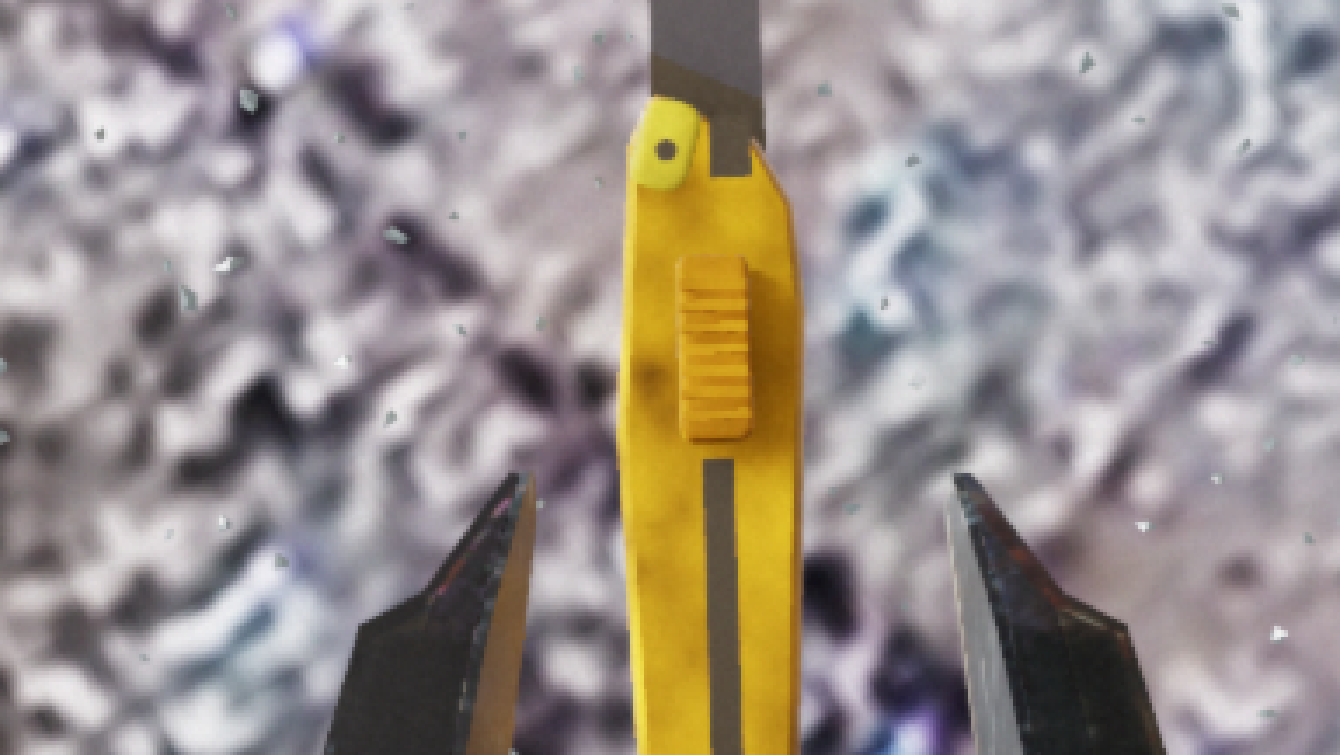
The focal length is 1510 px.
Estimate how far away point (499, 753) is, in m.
0.15
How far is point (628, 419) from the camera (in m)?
0.21
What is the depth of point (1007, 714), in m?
0.14
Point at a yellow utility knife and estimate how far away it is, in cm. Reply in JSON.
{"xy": [676, 457], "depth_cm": 20.7}
